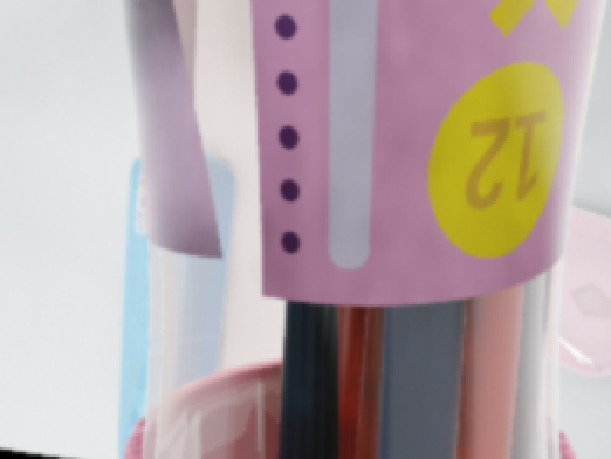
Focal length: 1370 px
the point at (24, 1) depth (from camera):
16 inches.
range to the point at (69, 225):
15 inches.
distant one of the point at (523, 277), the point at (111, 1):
The point at (111, 1).
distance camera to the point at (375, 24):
4 inches.
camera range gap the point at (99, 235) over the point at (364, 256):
11 inches.
